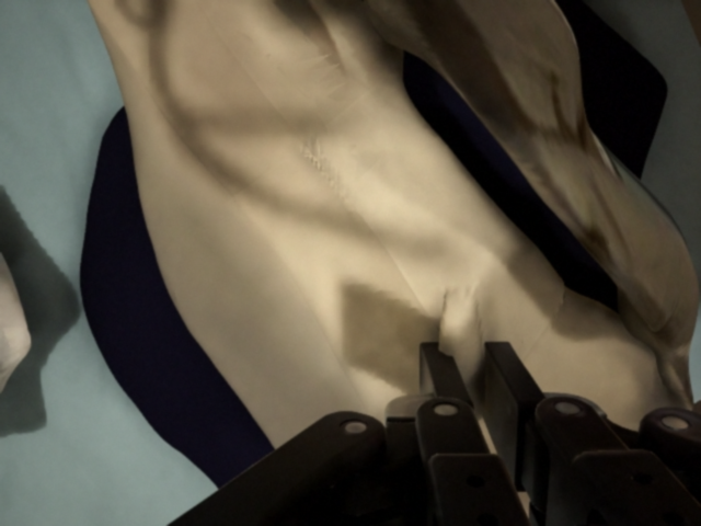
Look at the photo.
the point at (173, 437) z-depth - 0.26 m.
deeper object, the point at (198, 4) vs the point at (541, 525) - The point at (198, 4).
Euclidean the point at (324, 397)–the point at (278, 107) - 0.09 m.
